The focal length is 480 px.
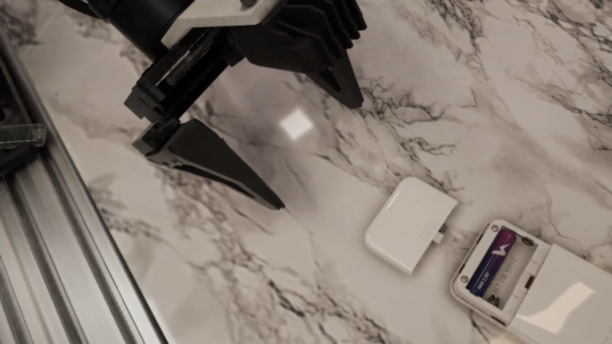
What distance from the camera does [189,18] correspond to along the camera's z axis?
0.653ft

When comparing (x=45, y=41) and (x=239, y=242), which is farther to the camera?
(x=45, y=41)

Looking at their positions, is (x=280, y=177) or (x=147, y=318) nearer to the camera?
(x=147, y=318)

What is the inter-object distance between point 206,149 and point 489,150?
0.190 meters

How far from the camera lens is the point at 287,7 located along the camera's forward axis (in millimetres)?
179

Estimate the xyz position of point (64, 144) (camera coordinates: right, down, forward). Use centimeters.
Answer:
(-18.6, -2.1, 37.2)

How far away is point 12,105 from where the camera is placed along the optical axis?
1.230 ft

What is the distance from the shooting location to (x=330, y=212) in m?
0.316

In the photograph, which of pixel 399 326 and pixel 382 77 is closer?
pixel 399 326

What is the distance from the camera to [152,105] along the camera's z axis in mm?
233

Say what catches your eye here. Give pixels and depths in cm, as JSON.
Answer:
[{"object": "purple battery", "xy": [496, 257], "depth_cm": 27.3}]

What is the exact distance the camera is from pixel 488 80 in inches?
13.56

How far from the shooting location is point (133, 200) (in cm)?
34.1

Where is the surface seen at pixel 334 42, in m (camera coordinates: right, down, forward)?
(0.010, -0.048, 0.178)

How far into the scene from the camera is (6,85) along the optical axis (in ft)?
1.265

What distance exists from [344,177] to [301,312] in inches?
3.67

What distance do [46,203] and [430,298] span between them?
0.898 ft

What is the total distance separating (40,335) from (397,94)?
0.943 feet
